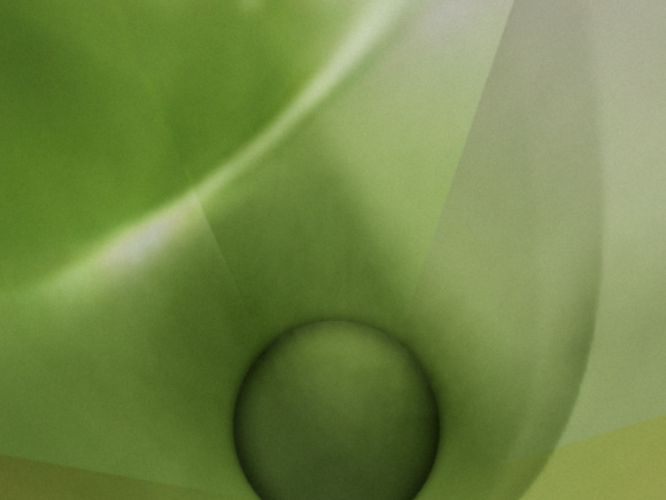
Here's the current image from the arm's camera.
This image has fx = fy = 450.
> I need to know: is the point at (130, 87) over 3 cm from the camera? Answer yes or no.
Yes
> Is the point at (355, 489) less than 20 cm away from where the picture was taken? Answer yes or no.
Yes
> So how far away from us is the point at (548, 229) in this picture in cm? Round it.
Approx. 7 cm
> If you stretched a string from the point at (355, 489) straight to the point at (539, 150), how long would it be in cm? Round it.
Approx. 9 cm
